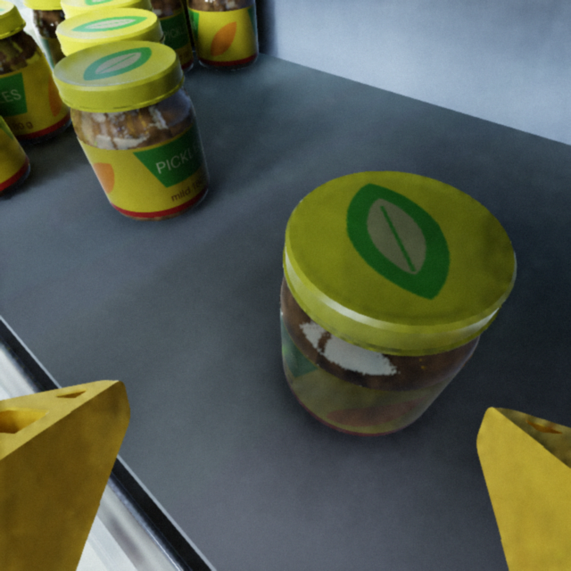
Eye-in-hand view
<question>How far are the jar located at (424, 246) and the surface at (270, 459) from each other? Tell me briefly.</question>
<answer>roughly 4 inches</answer>
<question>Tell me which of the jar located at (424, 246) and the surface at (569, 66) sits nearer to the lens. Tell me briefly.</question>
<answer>The nearer one is the jar located at (424, 246).</answer>
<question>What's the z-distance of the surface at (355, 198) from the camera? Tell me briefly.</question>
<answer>Close to 4 inches.</answer>
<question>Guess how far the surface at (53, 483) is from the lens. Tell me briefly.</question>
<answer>I'd say 3 inches.</answer>
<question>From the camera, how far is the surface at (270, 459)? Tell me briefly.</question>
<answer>That's 5 inches.</answer>
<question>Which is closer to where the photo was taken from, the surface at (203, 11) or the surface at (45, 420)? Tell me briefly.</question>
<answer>The closer one is the surface at (45, 420).</answer>
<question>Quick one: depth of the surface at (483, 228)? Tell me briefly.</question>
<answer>4 inches, roughly.</answer>
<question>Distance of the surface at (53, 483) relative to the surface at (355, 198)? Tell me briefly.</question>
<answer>approx 4 inches</answer>
